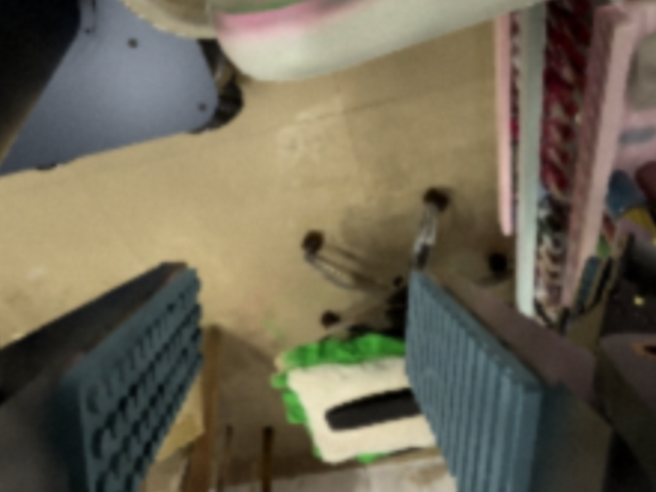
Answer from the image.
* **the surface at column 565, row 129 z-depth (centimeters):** 60
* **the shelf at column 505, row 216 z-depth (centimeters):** 99
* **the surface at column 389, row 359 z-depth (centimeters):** 106
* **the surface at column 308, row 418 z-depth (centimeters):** 118
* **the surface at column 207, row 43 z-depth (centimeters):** 95
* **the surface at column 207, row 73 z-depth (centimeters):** 84
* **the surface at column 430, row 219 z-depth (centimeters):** 128
